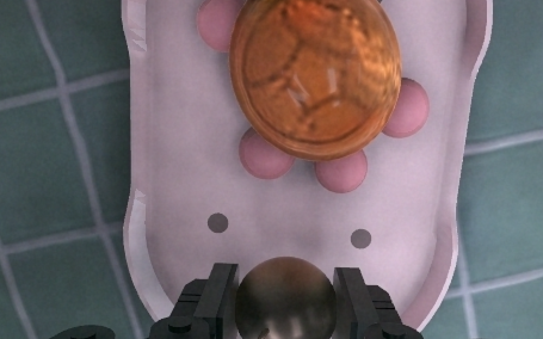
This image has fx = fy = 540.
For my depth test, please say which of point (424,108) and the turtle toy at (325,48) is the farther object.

point (424,108)

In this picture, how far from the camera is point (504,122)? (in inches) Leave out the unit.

6.9

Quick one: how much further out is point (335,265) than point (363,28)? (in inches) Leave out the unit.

1.6

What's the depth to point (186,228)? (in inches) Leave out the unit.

7.1

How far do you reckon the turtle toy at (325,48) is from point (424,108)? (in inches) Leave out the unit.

1.6

